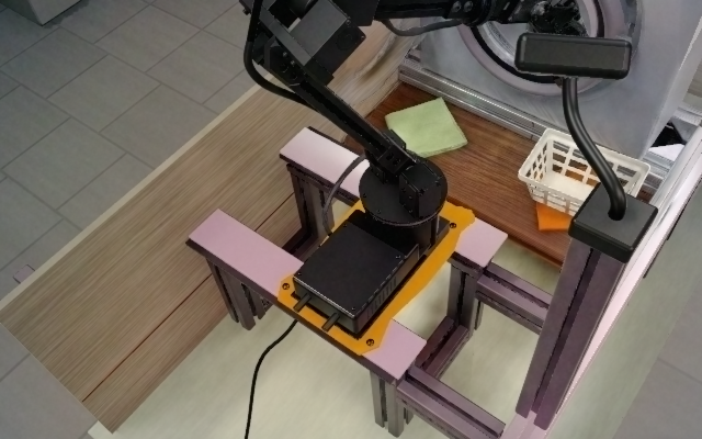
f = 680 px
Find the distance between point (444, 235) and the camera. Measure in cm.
82.2 centimetres
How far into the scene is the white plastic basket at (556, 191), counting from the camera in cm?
89.4 centimetres
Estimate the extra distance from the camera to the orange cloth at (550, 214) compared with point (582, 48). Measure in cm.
47.1 centimetres
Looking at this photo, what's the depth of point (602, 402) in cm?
92.4 centimetres
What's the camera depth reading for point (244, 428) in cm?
93.6 centimetres
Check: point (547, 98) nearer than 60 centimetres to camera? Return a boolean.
false
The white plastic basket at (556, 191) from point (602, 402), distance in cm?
29.5 centimetres
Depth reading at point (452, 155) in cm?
103.7 centimetres
